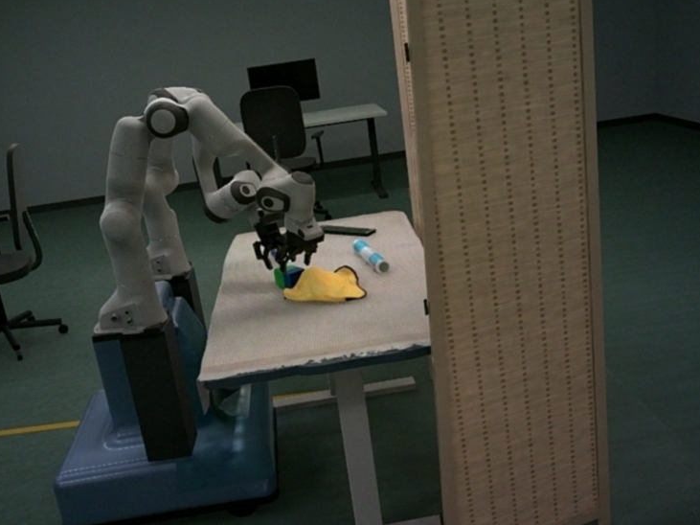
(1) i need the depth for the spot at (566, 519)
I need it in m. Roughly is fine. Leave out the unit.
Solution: 2.3
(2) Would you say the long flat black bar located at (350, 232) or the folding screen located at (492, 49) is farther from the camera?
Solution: long flat black bar
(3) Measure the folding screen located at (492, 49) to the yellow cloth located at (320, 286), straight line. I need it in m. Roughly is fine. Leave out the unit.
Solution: 0.9
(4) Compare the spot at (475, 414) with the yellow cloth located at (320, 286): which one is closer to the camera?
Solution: spot at (475, 414)
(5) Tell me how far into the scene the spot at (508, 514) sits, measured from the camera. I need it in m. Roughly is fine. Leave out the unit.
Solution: 2.2
